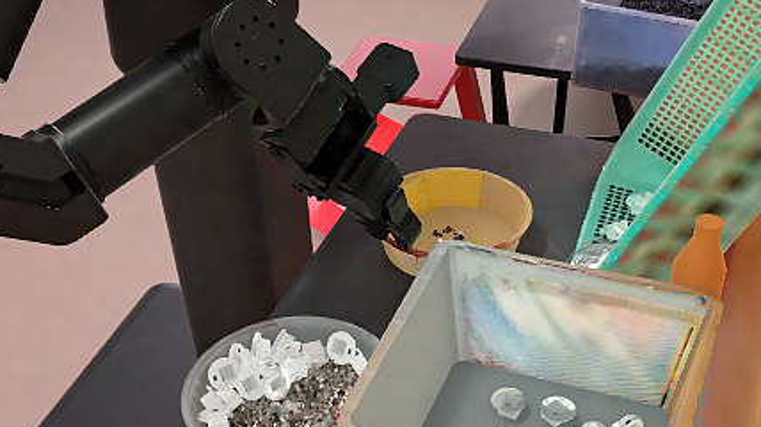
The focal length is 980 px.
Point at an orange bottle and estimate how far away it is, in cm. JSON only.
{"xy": [696, 262], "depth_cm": 96.5}
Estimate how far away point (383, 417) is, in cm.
94.1
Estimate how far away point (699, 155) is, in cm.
93.9
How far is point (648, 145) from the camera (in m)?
1.341
